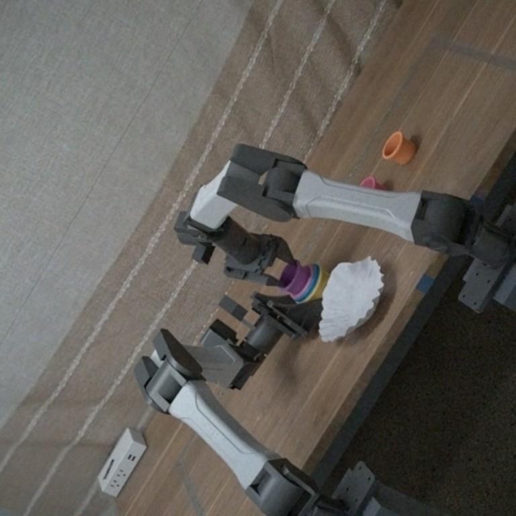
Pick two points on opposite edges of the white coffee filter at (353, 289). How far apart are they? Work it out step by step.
True span ~ 16.5 cm
Opposite edges: (332, 341), (367, 257)
Span in the image = sqrt((367 - 332)**2 + (341 - 257)**2) = 91 px
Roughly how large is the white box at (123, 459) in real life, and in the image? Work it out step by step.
True span ~ 15.8 cm
Opposite edges: (104, 492), (140, 432)
Span in the image = sqrt((140 - 104)**2 + (492 - 432)**2) = 70 px
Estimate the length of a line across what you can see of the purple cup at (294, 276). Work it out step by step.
True span ~ 5.8 cm
Opposite edges: (287, 291), (300, 264)
Span in the image = sqrt((300 - 287)**2 + (291 - 264)**2) = 30 px
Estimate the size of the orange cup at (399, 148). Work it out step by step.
True span ~ 5.2 cm
Opposite edges: (389, 159), (408, 140)
Span in the image = sqrt((408 - 389)**2 + (159 - 140)**2) = 27 px
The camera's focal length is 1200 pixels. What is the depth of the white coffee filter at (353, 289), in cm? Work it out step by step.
Depth = focal length * true span / span in the image = 1200 * 16.5 / 91 = 217.6 cm
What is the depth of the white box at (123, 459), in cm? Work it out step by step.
Depth = focal length * true span / span in the image = 1200 * 15.8 / 70 = 270.9 cm
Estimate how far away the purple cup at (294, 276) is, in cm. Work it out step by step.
Depth = focal length * true span / span in the image = 1200 * 5.8 / 30 = 232.0 cm
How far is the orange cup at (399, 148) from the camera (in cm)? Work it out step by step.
Depth = focal length * true span / span in the image = 1200 * 5.2 / 27 = 231.1 cm
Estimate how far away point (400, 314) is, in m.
2.063
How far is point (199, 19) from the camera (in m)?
2.592
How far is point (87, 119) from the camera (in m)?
2.589
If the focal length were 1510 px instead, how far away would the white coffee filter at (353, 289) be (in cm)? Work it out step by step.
Depth = focal length * true span / span in the image = 1510 * 16.5 / 91 = 273.8 cm
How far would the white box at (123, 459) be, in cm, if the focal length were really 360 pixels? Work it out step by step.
Depth = focal length * true span / span in the image = 360 * 15.8 / 70 = 81.3 cm
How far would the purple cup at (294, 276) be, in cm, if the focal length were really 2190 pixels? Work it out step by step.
Depth = focal length * true span / span in the image = 2190 * 5.8 / 30 = 423.4 cm
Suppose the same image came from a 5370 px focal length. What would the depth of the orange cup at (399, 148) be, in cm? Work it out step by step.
Depth = focal length * true span / span in the image = 5370 * 5.2 / 27 = 1034.2 cm
